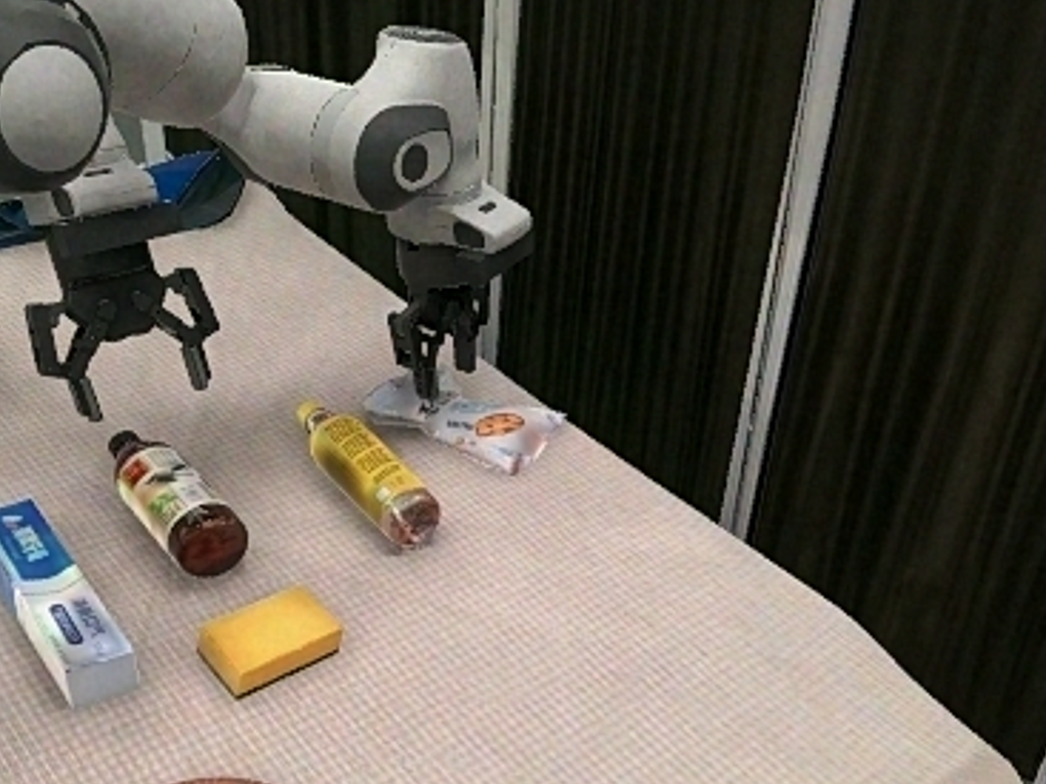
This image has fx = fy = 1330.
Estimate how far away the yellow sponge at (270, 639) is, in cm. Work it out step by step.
Actual size ~ 10.2 cm
Edge pixels: (208, 667), (330, 613)
Size in pixels = sqrt((330 - 208)**2 + (667 - 613)**2) = 133 px
Distance = focal length * actual size / size in pixels = 1330 * 10.2 / 133 = 102.0 cm
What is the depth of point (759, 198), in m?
1.69
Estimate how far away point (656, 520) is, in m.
1.28
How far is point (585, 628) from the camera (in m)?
1.15
